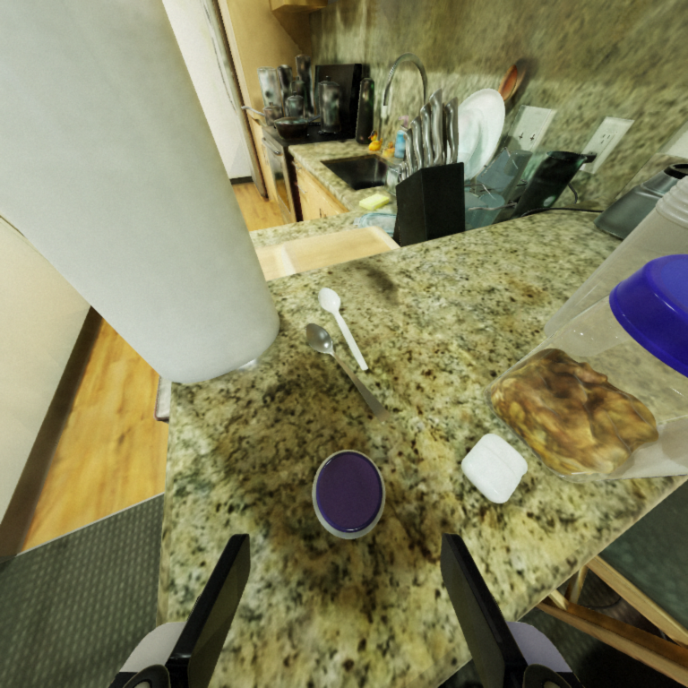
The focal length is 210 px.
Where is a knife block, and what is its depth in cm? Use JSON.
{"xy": [427, 207], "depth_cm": 51.2}
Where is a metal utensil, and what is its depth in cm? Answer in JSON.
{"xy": [320, 339], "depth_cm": 31.8}
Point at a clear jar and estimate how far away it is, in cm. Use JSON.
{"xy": [595, 395], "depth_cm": 15.6}
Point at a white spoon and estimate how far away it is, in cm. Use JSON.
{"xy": [332, 304], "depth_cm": 36.7}
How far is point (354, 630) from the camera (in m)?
0.16
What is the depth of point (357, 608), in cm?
16.6
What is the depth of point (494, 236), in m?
0.50
